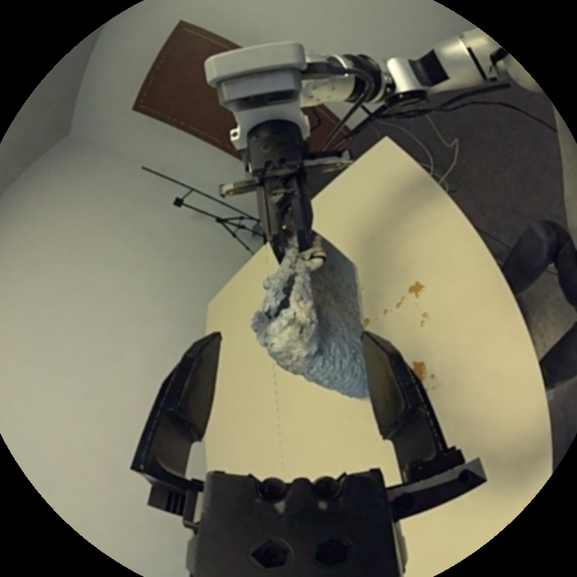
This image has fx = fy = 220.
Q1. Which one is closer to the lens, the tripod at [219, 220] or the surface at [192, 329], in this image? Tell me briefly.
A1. Should be the surface at [192, 329].

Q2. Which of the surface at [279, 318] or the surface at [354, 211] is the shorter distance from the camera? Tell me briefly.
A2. The nearer one is the surface at [279, 318].

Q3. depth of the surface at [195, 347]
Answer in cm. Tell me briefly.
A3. The camera is 8.6cm from the surface at [195, 347].

